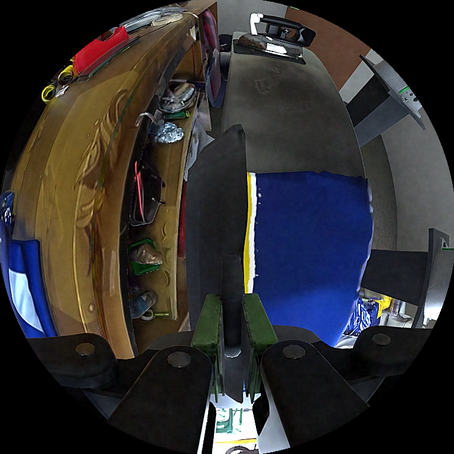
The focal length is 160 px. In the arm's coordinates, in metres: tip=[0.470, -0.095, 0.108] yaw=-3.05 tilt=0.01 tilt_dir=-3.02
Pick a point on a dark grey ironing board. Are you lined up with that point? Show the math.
Dark grey ironing board: at (294, 120)
Where the gripper would land: (227, 262)
Offset right in the image ≈ 0.126 m
Offset up in the image ≈ 0.245 m
Image right, in the arm's axes = (cos(yaw), sin(yaw)) = (cos(-3.05), sin(-3.05)) = (-0.996, -0.091)
Image up, in the arm's axes = (-sin(yaw), cos(yaw)) = (0.091, -0.996)
Move = offset right * image right + offset up * image up = 0.126 * (-0.996, -0.091) + 0.245 * (0.091, -0.996) = (-0.103, -0.255) m
Target = tip + move = (0.470, -0.095) + (-0.103, -0.255) = (0.367, -0.350) m
Distance to move = sqrt((-0.103)^2 + (-0.255)^2) = 0.275 m
Lined up (within 0.02 m)? 0.275 >= 0.02, so no
